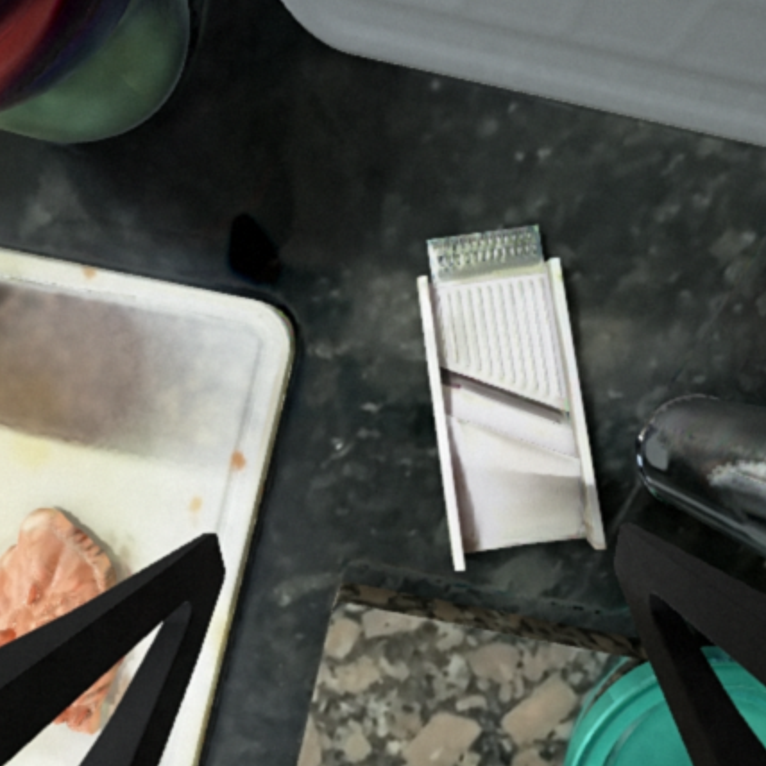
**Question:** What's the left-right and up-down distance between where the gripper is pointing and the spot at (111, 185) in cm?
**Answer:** 18.8 centimetres to the left, then 9.7 centimetres up

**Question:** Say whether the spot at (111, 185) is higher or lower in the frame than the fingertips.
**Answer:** Higher

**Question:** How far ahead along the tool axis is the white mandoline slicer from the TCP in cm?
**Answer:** 14.0 centimetres

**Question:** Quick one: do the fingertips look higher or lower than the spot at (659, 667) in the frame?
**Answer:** Higher

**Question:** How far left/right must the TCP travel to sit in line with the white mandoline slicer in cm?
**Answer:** 4.7 centimetres to the right

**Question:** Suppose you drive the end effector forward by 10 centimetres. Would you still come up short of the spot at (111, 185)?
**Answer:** Yes

